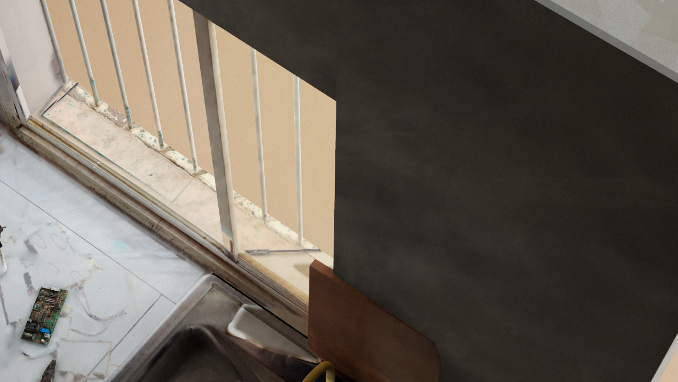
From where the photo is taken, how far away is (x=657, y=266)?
207.1 cm

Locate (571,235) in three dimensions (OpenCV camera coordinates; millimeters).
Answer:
(354, 68, 2164)

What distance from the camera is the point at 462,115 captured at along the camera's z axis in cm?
210.3

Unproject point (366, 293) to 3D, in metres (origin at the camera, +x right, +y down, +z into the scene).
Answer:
(0.056, 0.206, 2.856)

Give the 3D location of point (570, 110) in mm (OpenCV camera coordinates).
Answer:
(312, -109, 1913)

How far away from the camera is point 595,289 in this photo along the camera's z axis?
88.32 inches

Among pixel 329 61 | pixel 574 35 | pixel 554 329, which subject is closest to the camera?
pixel 574 35

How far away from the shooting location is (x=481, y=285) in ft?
8.181

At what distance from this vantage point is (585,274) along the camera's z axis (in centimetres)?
222.6

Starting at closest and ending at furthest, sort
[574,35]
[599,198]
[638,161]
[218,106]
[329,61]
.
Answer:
[574,35] → [638,161] → [599,198] → [329,61] → [218,106]

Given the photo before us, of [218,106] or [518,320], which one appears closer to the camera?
[518,320]

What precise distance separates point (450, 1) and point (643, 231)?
43.9 cm

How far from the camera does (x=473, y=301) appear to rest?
2564mm

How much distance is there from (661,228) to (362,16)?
52.6 cm

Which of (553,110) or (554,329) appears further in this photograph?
(554,329)

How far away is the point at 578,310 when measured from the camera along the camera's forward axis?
233.0 centimetres

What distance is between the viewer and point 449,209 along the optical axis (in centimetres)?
235.3

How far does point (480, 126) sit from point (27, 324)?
155.0 cm

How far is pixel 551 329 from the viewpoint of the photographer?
2447mm

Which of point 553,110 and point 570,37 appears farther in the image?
point 553,110

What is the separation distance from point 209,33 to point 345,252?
532 millimetres

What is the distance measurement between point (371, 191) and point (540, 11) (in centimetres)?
76.0

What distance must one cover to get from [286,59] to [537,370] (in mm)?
761
